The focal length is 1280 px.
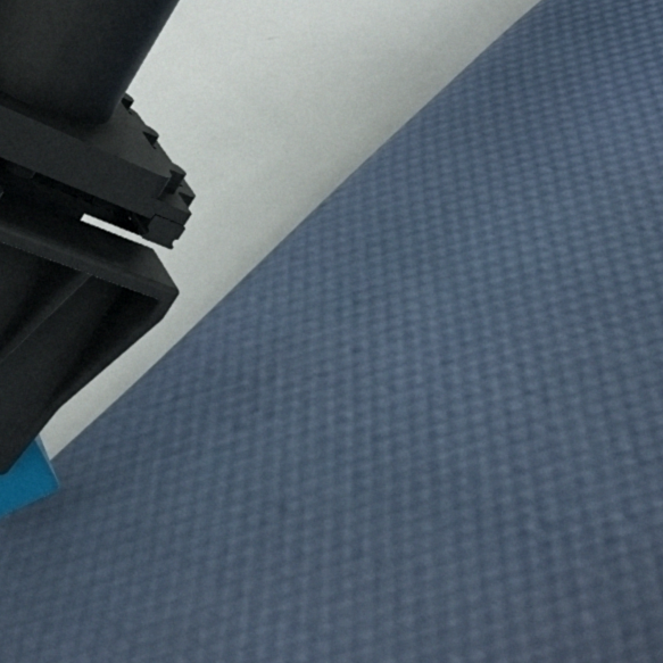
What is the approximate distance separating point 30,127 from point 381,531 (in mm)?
149

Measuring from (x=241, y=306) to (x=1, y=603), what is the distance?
0.131 metres

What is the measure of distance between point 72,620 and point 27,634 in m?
0.013

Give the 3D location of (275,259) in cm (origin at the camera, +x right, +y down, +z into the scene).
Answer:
(-1.9, -2.5, 44.6)

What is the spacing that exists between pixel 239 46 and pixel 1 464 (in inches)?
12.78

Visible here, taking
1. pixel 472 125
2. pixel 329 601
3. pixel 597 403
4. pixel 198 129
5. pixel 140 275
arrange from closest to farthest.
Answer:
1. pixel 140 275
2. pixel 329 601
3. pixel 597 403
4. pixel 472 125
5. pixel 198 129

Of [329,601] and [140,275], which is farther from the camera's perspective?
[329,601]

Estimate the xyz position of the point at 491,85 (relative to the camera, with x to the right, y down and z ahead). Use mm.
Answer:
(61, -94, 499)

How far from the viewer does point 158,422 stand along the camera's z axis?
15.59 inches

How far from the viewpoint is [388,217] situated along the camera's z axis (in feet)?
1.479

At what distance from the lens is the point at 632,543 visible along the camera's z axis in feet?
1.085

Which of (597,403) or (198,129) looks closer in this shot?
(597,403)

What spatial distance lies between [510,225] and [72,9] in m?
0.208

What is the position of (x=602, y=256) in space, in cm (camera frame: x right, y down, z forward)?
(8.6, -2.4, 41.5)

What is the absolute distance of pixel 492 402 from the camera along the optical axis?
1.234 ft

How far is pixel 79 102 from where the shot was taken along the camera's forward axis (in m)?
0.277

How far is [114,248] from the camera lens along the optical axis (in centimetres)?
29.9

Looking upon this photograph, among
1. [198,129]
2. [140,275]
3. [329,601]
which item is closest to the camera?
[140,275]

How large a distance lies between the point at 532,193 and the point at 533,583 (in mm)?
164

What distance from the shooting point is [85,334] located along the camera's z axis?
319 millimetres

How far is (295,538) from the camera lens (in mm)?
352

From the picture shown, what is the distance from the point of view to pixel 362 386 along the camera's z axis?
1.283 ft
